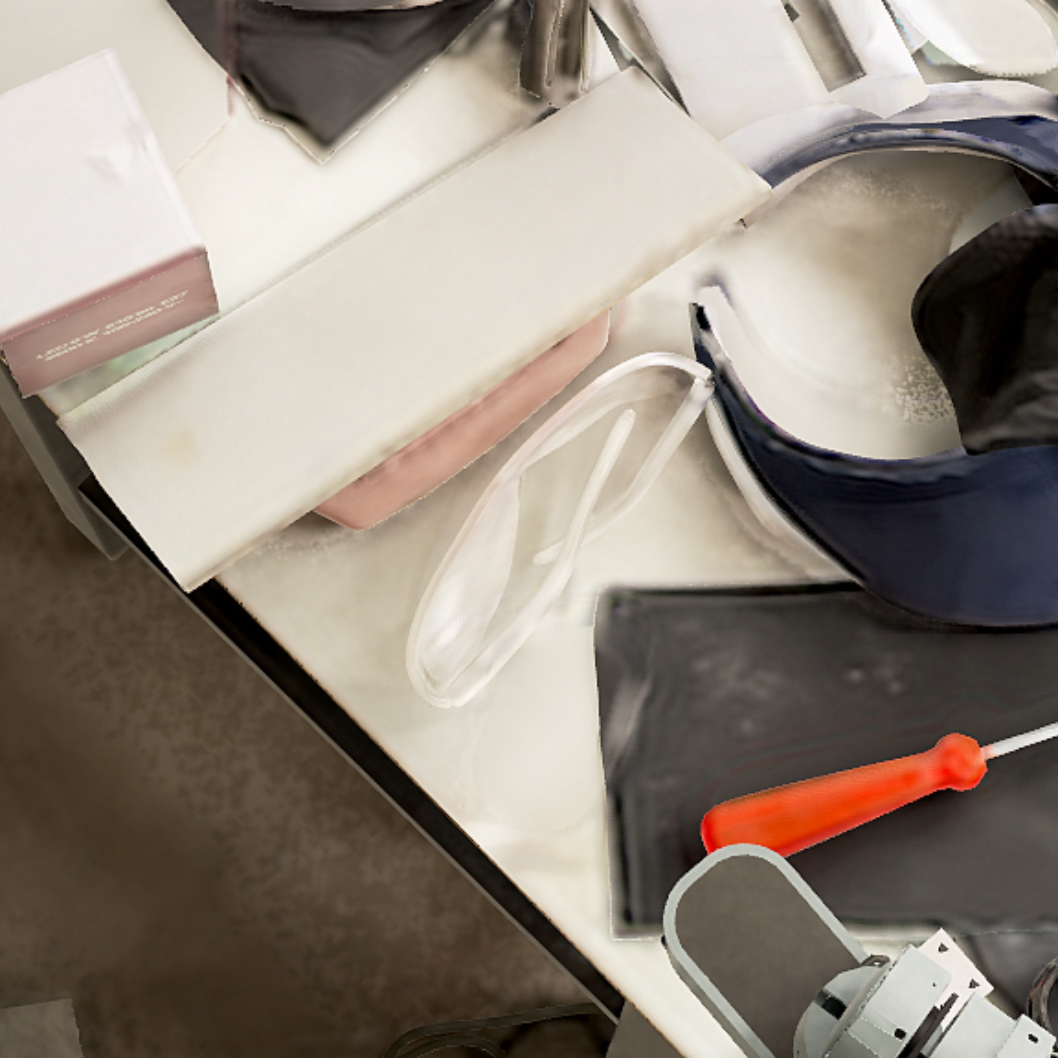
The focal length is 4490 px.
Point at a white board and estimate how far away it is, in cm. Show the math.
Position in the image: (447, 377)
Endpoints: (132, 524), (733, 154)
Size in pixels = √((733 - 132)² + (524 - 154)²) = 706 px
Real size ≈ 26.6 cm
Distance from the camera = focal length × real size / size in pixels = 4490 × 26.6 / 706 = 169.2 cm
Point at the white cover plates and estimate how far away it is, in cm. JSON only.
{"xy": [717, 52], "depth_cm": 176.2}
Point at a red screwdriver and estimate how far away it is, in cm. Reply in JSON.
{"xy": [785, 812], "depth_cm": 169.1}
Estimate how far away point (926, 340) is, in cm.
171.0
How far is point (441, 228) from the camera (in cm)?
173.7
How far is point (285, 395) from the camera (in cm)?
170.3
